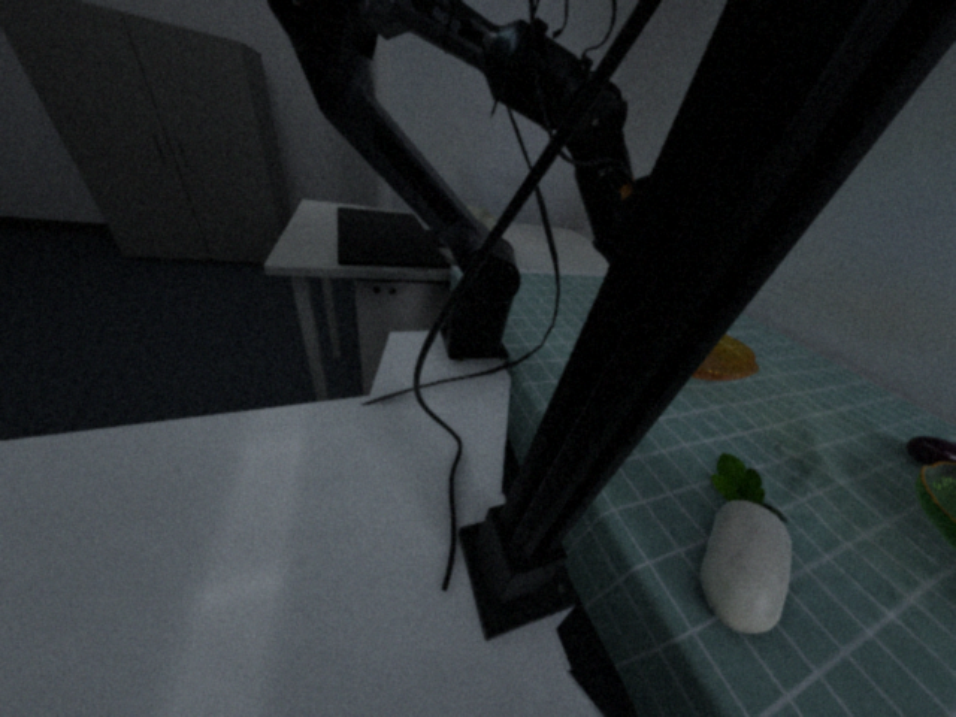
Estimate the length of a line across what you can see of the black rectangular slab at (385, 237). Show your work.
True size ~ 27.3 cm
Opposite edges: (337, 236), (431, 239)
Size in the image = sqrt((431 - 337)**2 + (239 - 236)**2) = 94 px
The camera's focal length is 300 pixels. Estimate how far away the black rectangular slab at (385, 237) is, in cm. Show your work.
Depth = focal length * true size / size in the image = 300 * 27.3 / 94 = 87.1 cm
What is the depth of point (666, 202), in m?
0.081
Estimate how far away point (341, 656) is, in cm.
18.8
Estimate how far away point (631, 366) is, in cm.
9.4
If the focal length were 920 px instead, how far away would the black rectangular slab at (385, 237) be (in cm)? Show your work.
Depth = focal length * true size / size in the image = 920 * 27.3 / 94 = 267.2 cm
